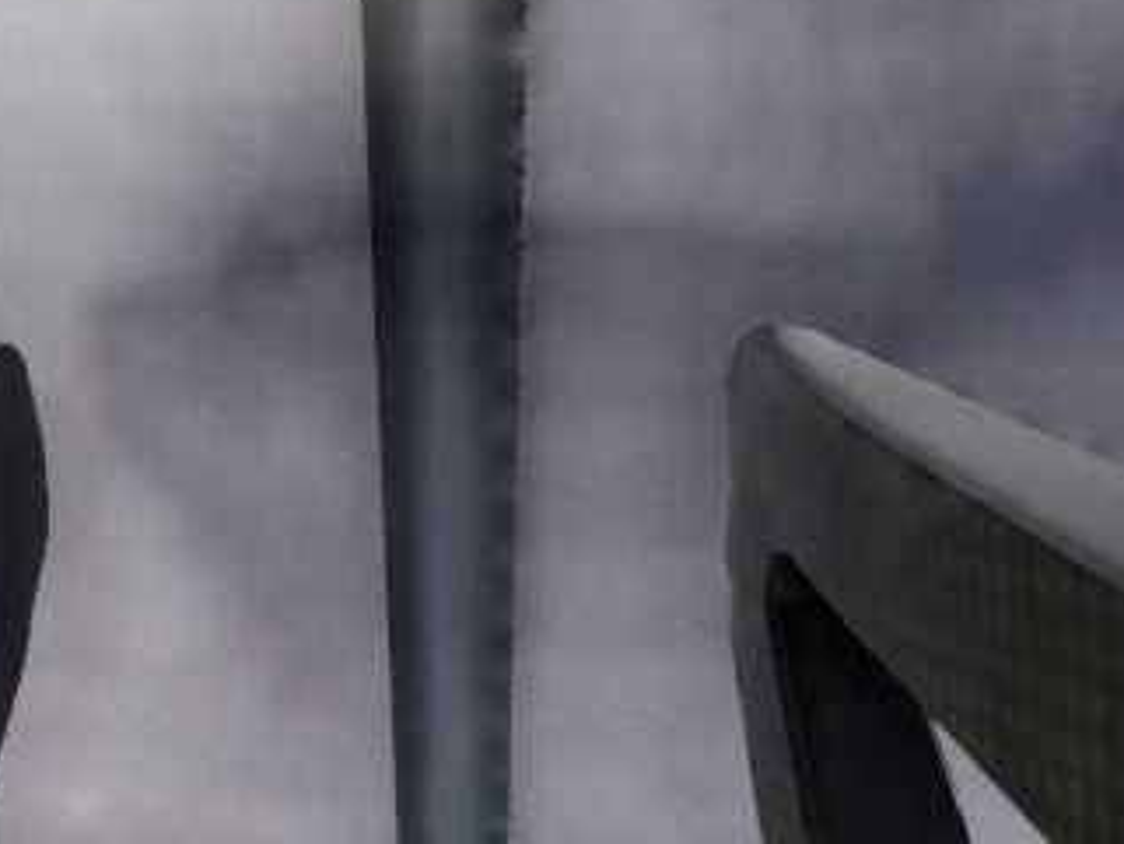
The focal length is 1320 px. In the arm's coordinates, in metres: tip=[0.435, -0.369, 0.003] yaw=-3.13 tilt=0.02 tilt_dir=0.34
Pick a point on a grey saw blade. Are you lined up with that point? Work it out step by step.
Grey saw blade: at (449, 274)
Where the gripper would land: (390, 338)
Gap right in the picture: about 0.004 m
Gap up in the picture: about 0.005 m
Picture right, in the arm's axes = (cos(yaw), sin(yaw)) = (cos(-3.13), sin(-3.13)) = (-1.000, -0.012)
Picture up, in the arm's axes = (-sin(yaw), cos(yaw)) = (0.012, -1.000)
Move = gap right * picture right + gap up * picture up = 0.004 * (-1.000, -0.012) + 0.005 * (0.012, -1.000) = (-0.004, -0.005) m
New position = tip + move = (0.435, -0.369) + (-0.004, -0.005) = (0.431, -0.374) m
Length of the move = sqrt((-0.004)^2 + (-0.005)^2) = 0.006 m
Lined up (within 0.02 m)? 0.006 < 0.02, so yes
